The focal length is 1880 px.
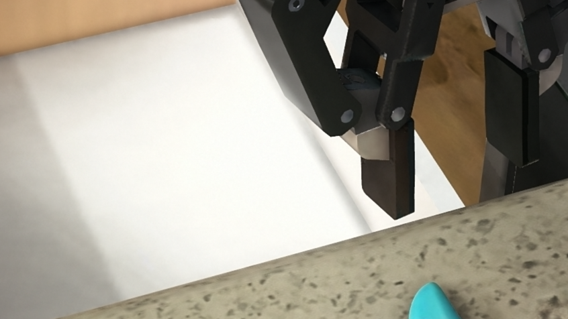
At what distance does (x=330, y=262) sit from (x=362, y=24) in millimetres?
163

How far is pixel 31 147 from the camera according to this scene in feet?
3.136

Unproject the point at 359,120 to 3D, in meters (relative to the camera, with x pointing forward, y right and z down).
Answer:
(0.582, 0.023, -0.012)

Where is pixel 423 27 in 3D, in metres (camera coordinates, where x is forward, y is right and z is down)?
(0.563, 0.042, -0.040)

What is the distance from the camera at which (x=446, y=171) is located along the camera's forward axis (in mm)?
1998

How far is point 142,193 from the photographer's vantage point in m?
0.933

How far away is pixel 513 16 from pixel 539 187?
18.4 cm

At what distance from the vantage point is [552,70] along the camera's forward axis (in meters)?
0.615

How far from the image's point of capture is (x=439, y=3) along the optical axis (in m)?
0.561

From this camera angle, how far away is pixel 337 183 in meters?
0.941

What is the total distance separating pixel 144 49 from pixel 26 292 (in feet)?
0.604

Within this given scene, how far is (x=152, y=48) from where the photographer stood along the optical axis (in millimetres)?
1015

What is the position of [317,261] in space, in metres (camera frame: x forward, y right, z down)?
(0.723, 0.013, 0.039)

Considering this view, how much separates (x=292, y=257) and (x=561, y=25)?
17.0cm

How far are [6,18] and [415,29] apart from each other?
1.541 ft

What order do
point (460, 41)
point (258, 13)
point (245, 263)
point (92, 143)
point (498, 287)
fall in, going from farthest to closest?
point (460, 41) → point (92, 143) → point (245, 263) → point (498, 287) → point (258, 13)

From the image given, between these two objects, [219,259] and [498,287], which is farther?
[219,259]

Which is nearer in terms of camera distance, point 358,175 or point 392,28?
point 392,28

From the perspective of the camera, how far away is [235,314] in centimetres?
70.3

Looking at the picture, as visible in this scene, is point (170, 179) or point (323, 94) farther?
point (170, 179)

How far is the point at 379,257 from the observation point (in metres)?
0.725

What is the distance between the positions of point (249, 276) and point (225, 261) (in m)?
0.184

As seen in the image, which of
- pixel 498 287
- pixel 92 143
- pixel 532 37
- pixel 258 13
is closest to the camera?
pixel 258 13
